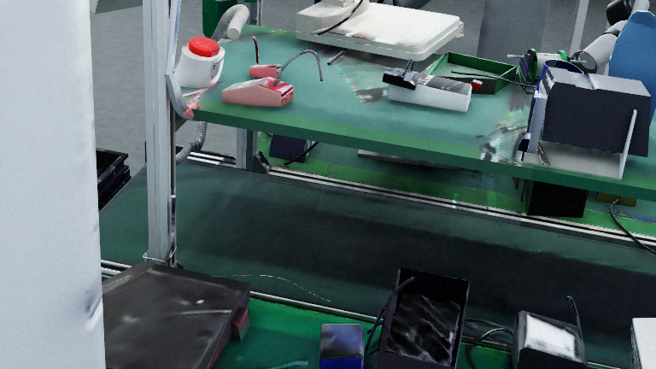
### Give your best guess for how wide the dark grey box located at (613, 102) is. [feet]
Approx. 0.6 feet

